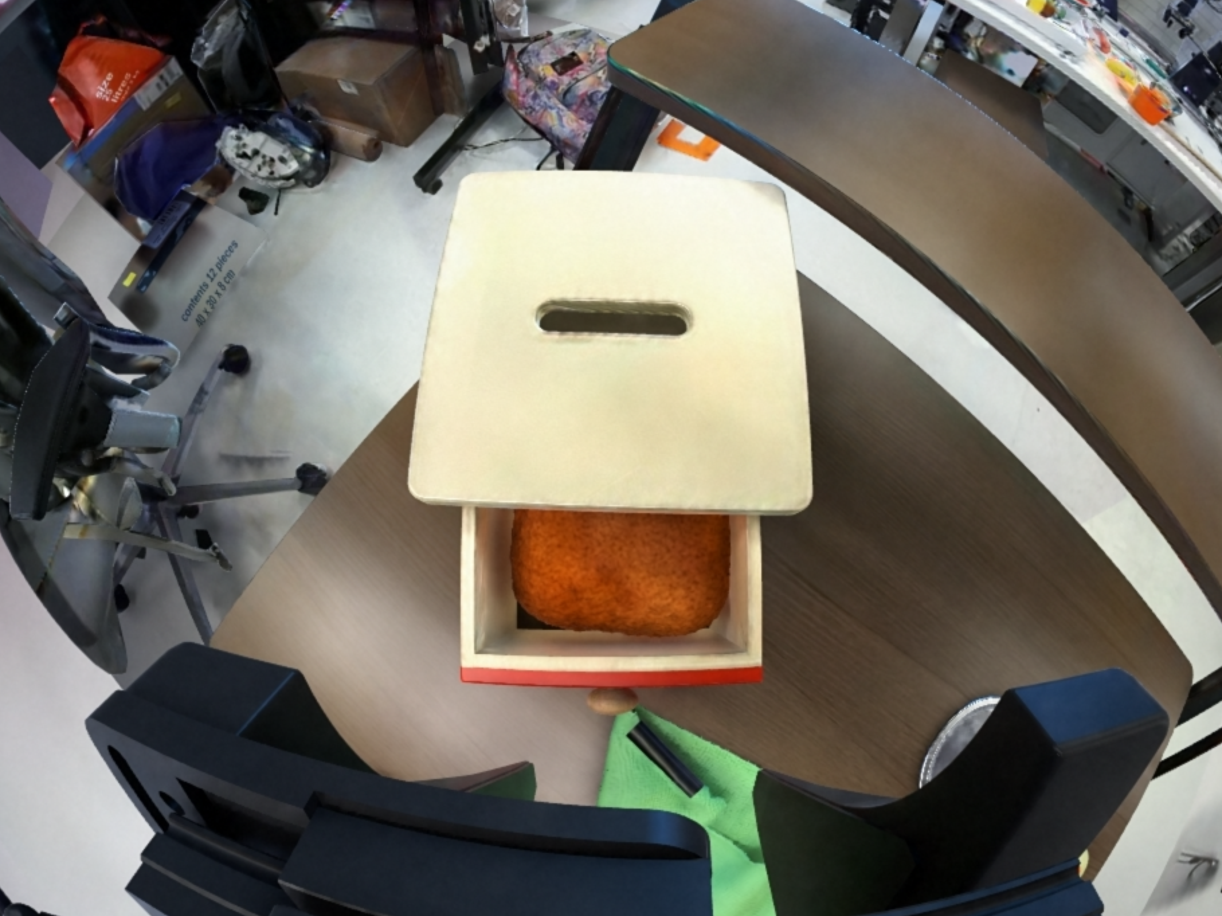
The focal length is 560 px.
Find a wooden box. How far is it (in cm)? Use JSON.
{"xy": [646, 278], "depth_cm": 21.3}
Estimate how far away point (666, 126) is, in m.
1.276
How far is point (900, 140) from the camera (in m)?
0.222
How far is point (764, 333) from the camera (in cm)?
20.9
